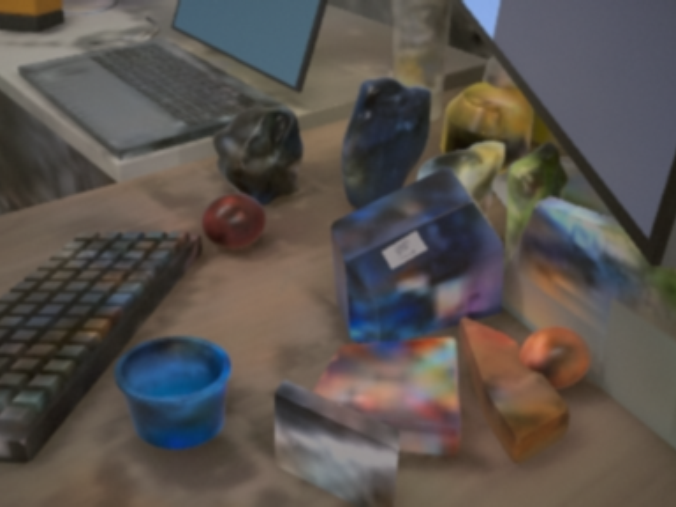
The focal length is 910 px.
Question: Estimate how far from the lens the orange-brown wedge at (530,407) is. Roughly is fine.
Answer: approximately 57 centimeters

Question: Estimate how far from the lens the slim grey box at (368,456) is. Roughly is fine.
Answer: approximately 50 centimeters

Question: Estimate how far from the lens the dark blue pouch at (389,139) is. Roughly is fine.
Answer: approximately 82 centimeters

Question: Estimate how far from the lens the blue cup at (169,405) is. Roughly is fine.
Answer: approximately 55 centimeters

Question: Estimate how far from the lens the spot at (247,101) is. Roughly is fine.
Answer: approximately 112 centimeters

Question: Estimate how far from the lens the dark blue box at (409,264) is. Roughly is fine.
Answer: approximately 65 centimeters

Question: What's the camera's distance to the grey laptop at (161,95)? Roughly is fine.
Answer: approximately 114 centimeters

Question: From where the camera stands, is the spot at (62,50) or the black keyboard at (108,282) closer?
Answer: the black keyboard at (108,282)

